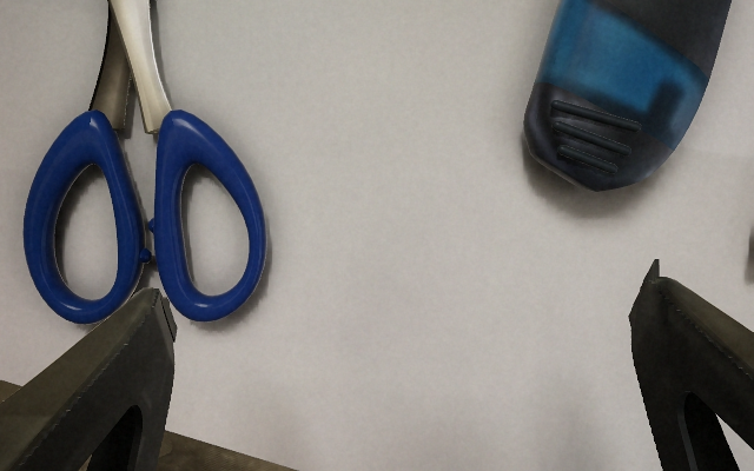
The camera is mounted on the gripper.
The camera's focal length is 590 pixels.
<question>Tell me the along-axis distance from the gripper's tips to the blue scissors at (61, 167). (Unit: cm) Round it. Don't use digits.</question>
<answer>six centimetres</answer>
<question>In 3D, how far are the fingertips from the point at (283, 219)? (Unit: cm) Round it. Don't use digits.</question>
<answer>eight centimetres</answer>
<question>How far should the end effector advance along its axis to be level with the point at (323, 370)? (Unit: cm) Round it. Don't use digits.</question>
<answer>four centimetres</answer>
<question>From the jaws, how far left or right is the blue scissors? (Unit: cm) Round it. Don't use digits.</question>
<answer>left nine centimetres</answer>
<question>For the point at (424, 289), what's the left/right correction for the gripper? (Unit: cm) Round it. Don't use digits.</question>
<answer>right one centimetre</answer>
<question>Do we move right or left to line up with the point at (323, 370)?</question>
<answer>left</answer>
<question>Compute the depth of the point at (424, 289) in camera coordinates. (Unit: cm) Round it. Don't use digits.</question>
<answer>seventeen centimetres</answer>
